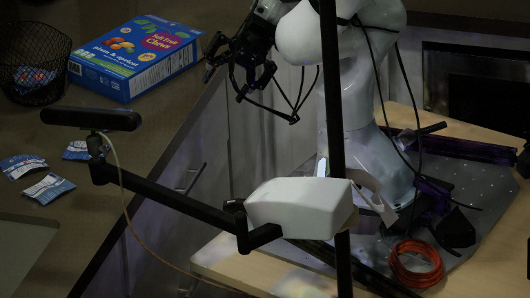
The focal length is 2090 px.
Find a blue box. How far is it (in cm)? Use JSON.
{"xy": [123, 65], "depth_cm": 422.9}
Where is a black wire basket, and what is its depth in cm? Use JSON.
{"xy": [59, 81], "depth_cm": 420.7}
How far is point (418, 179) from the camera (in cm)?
392.4
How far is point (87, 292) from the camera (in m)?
3.78
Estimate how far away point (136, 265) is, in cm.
399.9
